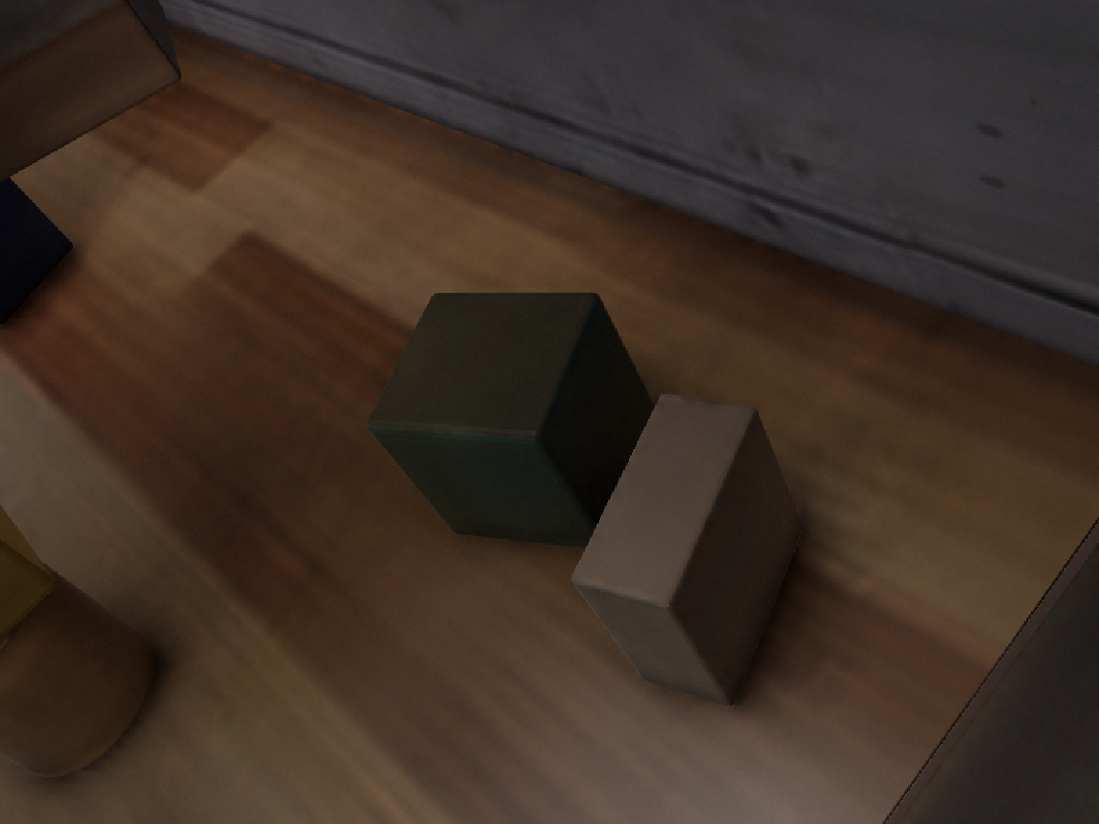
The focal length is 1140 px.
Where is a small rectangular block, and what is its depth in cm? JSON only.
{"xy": [720, 542], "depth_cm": 14.1}
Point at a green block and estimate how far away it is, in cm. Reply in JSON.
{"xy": [483, 393], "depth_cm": 16.2}
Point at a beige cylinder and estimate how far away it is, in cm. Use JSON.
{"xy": [73, 649], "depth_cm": 17.9}
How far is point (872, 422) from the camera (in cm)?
17.3
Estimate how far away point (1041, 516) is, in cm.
15.3
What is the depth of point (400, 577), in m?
0.188
